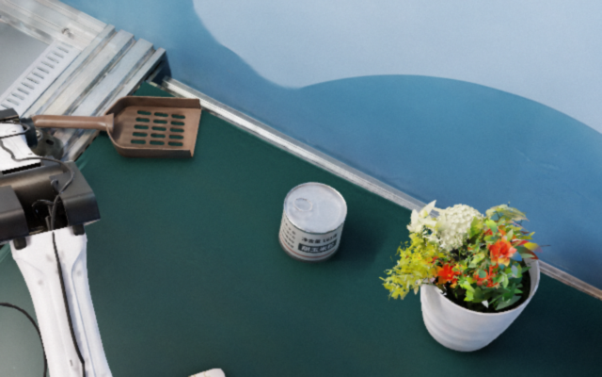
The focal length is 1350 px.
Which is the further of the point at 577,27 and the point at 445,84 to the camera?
the point at 445,84

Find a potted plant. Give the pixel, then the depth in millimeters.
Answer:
(497, 263), 1439 millimeters

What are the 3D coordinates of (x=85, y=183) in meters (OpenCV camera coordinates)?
(-0.195, -0.005, 1.218)

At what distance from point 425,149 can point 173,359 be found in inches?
16.52

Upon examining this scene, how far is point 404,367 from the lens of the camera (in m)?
1.528

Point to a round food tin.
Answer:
(319, 216)

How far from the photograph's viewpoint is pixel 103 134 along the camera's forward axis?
168.8cm

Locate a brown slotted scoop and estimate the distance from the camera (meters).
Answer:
(127, 106), 1.714 meters

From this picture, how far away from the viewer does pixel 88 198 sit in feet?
3.913

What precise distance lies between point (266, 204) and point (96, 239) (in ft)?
0.698

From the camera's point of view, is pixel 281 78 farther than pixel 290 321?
Yes

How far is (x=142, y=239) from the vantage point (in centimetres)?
159.4

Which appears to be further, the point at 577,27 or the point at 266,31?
the point at 266,31

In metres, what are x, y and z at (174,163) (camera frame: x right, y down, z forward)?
(-0.157, -0.031, 1.671)

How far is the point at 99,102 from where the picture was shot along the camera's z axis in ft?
5.649

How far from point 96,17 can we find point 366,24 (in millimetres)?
424

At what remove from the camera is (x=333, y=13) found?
1.593 metres

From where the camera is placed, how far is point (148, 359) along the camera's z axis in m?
1.494

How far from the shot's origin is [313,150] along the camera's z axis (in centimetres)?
177.0

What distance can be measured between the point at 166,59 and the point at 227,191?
0.815 ft
